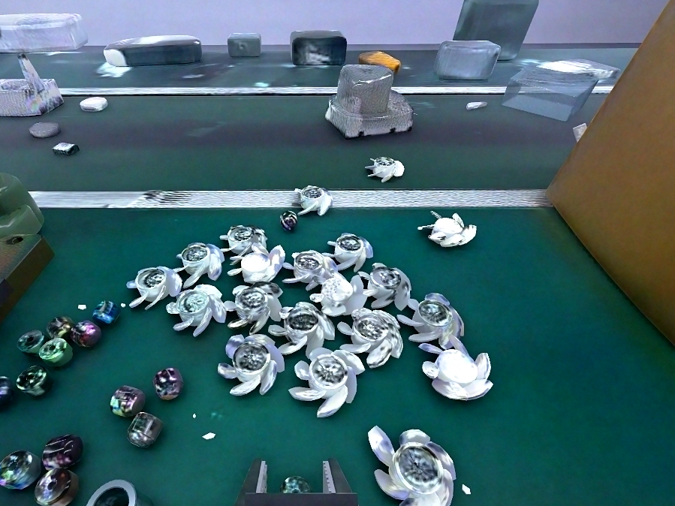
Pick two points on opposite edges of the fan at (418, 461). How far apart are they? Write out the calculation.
Real size ≈ 4.5 cm
Opposite edges: (383, 490), (439, 445)
Apparent size = √((439 − 383)² + (490 − 445)²) = 72 px
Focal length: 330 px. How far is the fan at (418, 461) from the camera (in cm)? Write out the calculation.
Distance = focal length × real size / apparent size = 330 × 4.5 / 72 = 20.6 cm
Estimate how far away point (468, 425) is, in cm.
22.8
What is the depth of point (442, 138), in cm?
56.2
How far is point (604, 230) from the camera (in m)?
0.33
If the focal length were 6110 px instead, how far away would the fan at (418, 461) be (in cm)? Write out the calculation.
Distance = focal length × real size / apparent size = 6110 × 4.5 / 72 = 381.9 cm
